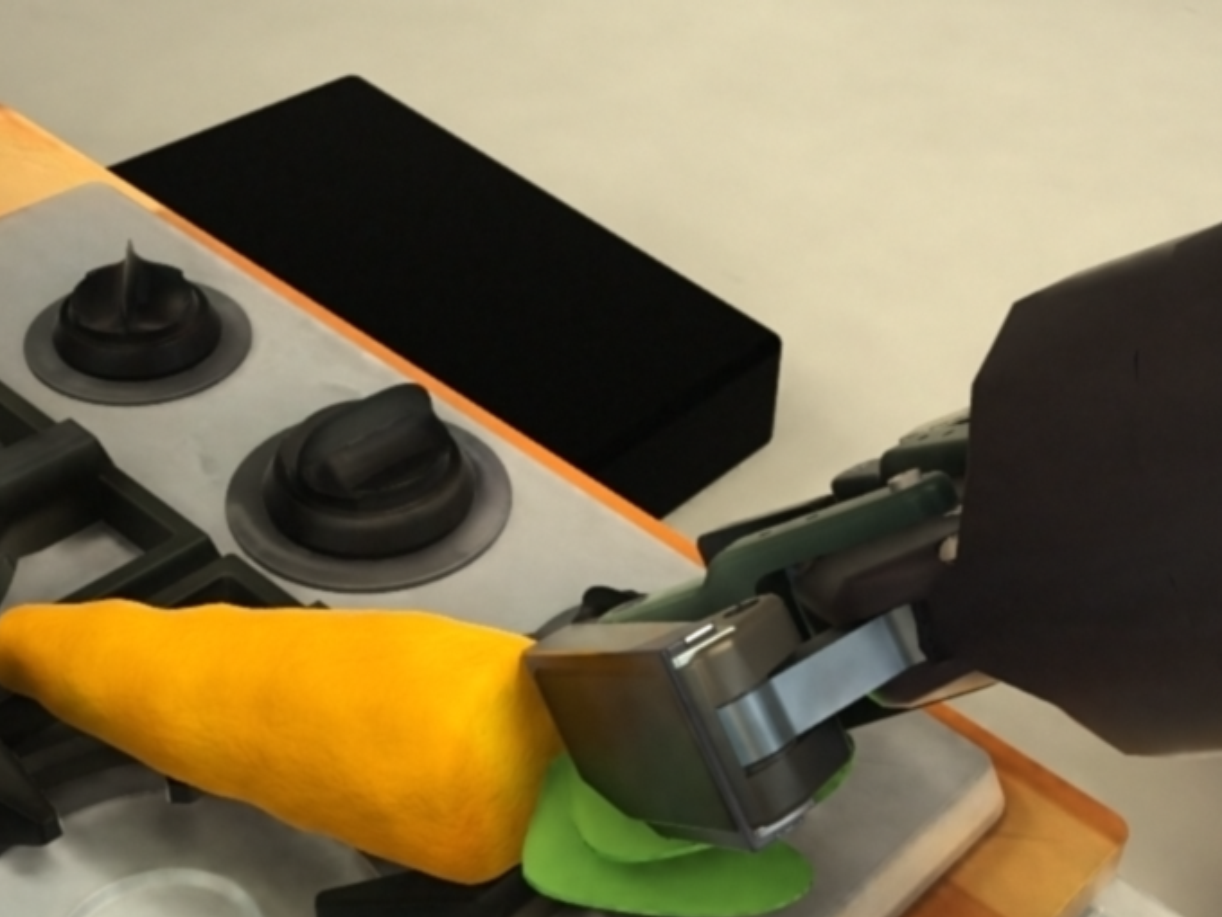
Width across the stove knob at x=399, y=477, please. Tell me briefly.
Something like 1.6 in.
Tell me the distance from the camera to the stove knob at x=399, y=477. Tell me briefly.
Roughly 15.2 in from the viewpoint.
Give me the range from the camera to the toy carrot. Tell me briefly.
Somewhere near 11.4 in.
